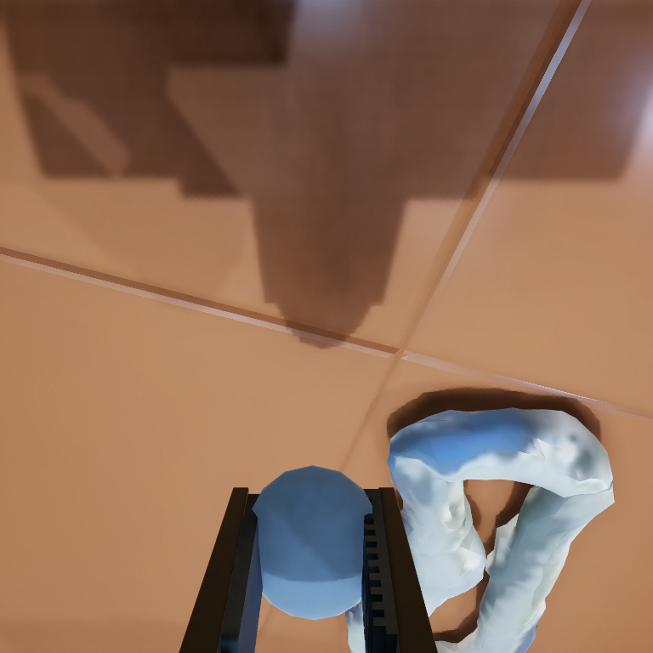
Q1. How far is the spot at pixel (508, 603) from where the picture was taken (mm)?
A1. 294 millimeters

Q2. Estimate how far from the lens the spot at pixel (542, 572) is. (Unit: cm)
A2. 27.6 centimeters

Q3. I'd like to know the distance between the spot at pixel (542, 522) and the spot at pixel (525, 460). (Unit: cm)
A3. 3.5 centimeters

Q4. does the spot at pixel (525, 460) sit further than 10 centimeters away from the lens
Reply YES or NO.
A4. YES

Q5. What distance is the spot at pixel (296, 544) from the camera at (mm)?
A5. 154 millimeters

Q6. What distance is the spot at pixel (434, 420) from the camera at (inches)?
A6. 9.7 inches

